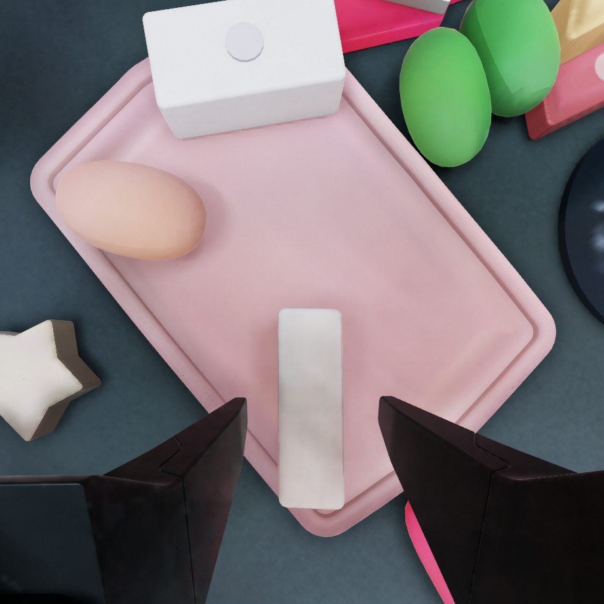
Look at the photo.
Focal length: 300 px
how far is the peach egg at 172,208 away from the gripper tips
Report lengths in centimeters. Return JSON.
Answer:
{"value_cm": 9.1}
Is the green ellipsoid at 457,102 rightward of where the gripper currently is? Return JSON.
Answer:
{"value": true}
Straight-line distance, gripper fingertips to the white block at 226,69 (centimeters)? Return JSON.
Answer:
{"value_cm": 13.8}
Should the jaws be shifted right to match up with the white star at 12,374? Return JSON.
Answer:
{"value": false}
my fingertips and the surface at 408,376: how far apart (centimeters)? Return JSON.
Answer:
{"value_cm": 5.8}
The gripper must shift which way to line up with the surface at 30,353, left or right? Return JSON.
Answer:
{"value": "left"}
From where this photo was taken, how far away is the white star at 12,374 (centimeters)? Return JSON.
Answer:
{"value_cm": 13.4}
